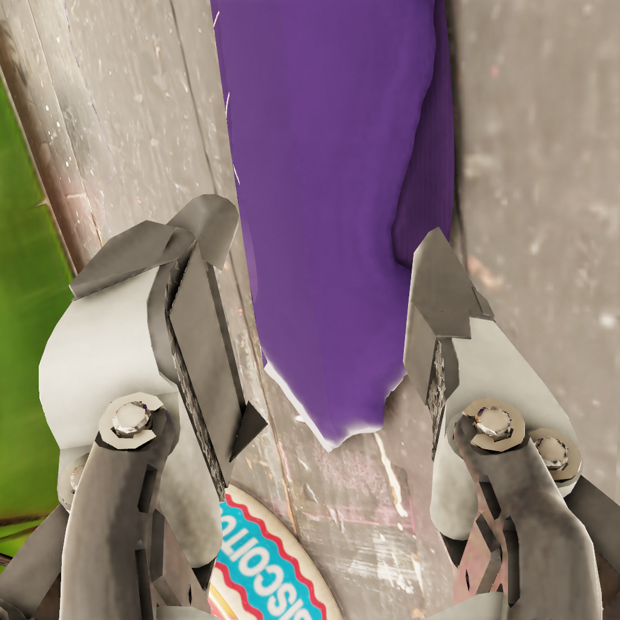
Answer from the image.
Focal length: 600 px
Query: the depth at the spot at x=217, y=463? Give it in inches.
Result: 4.8 inches from the camera.
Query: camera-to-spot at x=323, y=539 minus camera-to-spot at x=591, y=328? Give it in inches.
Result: Looks like 4.6 inches.
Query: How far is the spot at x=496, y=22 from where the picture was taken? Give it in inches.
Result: It's about 5.6 inches away.
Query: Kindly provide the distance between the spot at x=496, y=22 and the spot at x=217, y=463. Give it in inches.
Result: ~4.7 inches
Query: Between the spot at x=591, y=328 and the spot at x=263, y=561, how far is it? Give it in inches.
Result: 7.3 inches
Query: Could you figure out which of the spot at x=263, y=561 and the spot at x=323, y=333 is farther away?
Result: The spot at x=263, y=561 is the farther one.
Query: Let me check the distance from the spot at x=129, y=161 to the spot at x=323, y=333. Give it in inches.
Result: Around 5.2 inches.
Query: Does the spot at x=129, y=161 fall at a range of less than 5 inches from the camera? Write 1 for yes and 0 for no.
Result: 0
